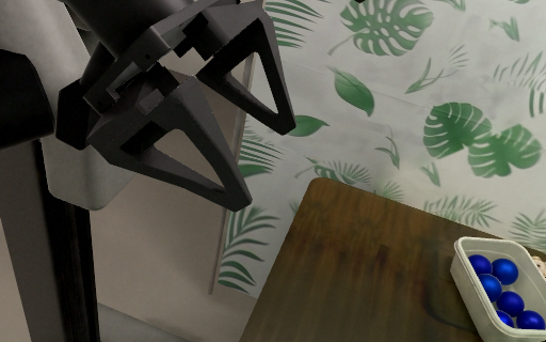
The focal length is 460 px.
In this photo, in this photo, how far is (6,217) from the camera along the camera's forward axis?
788 mm

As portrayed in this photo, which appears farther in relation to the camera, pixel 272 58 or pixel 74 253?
pixel 74 253

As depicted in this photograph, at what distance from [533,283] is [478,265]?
0.372 feet

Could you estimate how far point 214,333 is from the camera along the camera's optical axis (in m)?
1.588

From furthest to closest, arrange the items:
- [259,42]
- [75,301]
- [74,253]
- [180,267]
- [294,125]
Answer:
[180,267]
[75,301]
[74,253]
[294,125]
[259,42]

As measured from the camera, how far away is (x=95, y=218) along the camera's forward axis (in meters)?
1.897

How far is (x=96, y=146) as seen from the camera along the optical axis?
9.46 inches

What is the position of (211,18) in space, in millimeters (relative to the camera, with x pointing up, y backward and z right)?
(84, -255, -34)

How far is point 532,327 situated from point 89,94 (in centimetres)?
89.2

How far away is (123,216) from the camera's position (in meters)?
1.934

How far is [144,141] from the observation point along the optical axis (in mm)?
240

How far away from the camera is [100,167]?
0.615m

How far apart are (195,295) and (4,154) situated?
111.6cm

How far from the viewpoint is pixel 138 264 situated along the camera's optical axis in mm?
1757

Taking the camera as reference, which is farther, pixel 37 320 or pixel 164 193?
pixel 164 193

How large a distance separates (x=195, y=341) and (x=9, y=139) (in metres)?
1.315

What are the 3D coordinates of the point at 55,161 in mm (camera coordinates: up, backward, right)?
(12, -617, -291)
